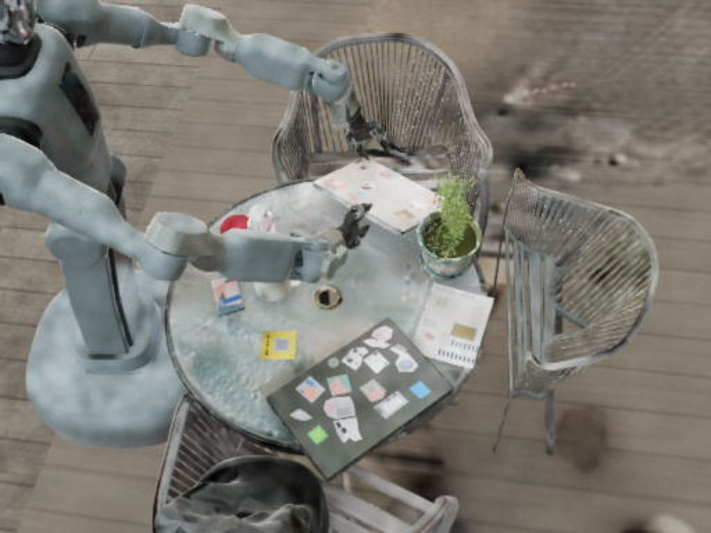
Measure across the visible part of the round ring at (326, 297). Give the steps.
Real size ≈ 7.5 cm
Opposite edges: (312, 297), (343, 297)
Apparent size = 343 - 312 = 31 px
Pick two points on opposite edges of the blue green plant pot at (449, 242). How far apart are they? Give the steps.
Real size ≈ 15.1 cm
Opposite edges: (425, 217), (480, 243)
Apparent size = √((480 - 425)² + (243 - 217)²) = 61 px
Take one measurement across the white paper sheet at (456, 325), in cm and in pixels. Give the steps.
Real size ≈ 15.2 cm
Opposite edges: (422, 315), (483, 334)
Apparent size = √((483 - 422)² + (334 - 315)²) = 64 px
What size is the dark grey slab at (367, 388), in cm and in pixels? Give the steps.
Real size ≈ 35.3 cm
Opposite edges: (295, 441), (420, 351)
Apparent size = √((420 - 295)² + (441 - 351)²) = 154 px
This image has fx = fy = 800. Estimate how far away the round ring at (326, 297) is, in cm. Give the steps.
Depth = focal length × real size / apparent size = 800 × 7.5 / 31 = 193.5 cm
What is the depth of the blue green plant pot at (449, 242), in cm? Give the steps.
Depth = focal length × real size / apparent size = 800 × 15.1 / 61 = 198.0 cm
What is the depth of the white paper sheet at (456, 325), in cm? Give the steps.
Depth = focal length × real size / apparent size = 800 × 15.2 / 64 = 190.0 cm
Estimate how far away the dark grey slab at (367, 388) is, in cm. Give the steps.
Depth = focal length × real size / apparent size = 800 × 35.3 / 154 = 183.4 cm
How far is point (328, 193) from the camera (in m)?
2.090
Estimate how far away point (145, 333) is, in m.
2.361
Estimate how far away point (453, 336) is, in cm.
189.4
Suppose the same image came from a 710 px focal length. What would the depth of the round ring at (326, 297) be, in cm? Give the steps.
Depth = focal length × real size / apparent size = 710 × 7.5 / 31 = 171.8 cm
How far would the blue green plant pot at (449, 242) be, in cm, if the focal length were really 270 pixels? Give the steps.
Depth = focal length × real size / apparent size = 270 × 15.1 / 61 = 66.8 cm
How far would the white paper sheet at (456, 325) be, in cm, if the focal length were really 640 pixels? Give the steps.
Depth = focal length × real size / apparent size = 640 × 15.2 / 64 = 152.0 cm
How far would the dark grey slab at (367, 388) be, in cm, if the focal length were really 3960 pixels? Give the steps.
Depth = focal length × real size / apparent size = 3960 × 35.3 / 154 = 907.7 cm
